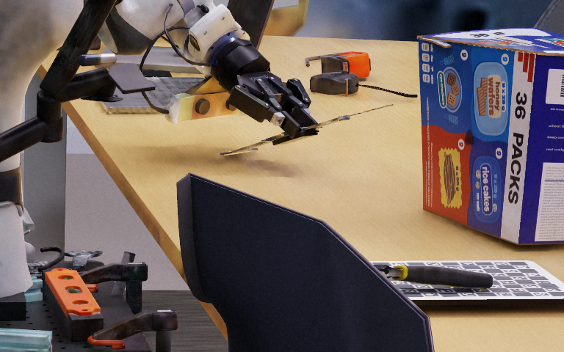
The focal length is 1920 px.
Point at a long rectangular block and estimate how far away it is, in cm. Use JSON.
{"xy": [78, 327], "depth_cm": 219.1}
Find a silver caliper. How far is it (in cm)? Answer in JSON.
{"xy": [284, 138], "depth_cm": 271.0}
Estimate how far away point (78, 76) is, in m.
1.965
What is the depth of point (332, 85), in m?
3.372
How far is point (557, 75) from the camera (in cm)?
228.1
